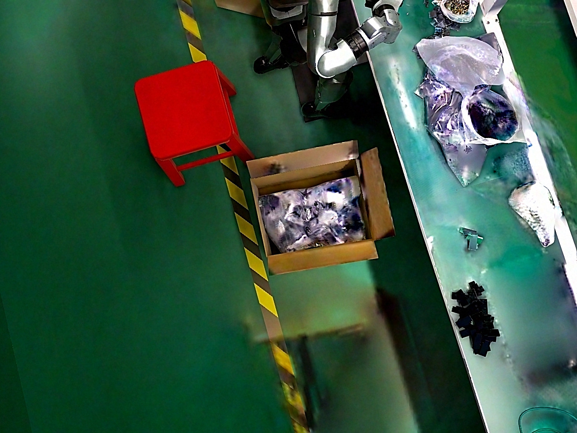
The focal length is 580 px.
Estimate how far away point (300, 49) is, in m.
1.66
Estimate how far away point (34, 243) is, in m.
2.36
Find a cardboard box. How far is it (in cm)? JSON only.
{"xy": [377, 207], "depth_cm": 201.7}
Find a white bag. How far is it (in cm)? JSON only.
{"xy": [538, 209], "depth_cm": 152.2}
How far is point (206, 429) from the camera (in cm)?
225.9
